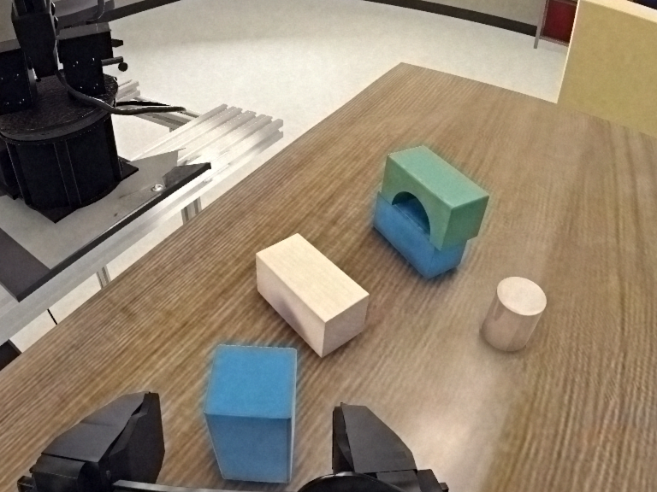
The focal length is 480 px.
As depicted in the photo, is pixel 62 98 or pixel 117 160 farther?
pixel 117 160

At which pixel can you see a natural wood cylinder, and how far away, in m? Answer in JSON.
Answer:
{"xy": [506, 311], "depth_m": 0.232}

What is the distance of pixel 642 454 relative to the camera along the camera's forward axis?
0.194 meters

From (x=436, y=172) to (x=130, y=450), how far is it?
0.221 meters

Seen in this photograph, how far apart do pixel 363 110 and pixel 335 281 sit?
0.279 metres

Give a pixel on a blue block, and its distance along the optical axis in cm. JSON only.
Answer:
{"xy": [236, 419], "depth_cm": 14.8}

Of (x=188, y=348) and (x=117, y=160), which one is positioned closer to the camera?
(x=188, y=348)

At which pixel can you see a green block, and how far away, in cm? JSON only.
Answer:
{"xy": [454, 213], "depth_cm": 24.7}

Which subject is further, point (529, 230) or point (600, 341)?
point (529, 230)

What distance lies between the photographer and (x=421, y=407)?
0.221 metres

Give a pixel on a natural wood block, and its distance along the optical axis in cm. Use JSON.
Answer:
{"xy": [300, 284], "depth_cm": 23.8}

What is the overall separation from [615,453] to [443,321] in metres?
0.122

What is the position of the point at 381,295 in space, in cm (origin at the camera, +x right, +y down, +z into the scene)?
(3.1, 2.9, 27.7)

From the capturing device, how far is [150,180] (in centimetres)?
35.1

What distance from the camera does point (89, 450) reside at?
9.2cm

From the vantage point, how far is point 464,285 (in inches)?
11.26

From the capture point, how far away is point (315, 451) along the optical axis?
0.201 metres

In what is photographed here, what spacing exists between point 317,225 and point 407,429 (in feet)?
0.518

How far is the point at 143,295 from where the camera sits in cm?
26.4

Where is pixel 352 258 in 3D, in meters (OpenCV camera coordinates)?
(0.015, 0.008, 0.301)

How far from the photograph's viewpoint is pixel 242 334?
0.249 m
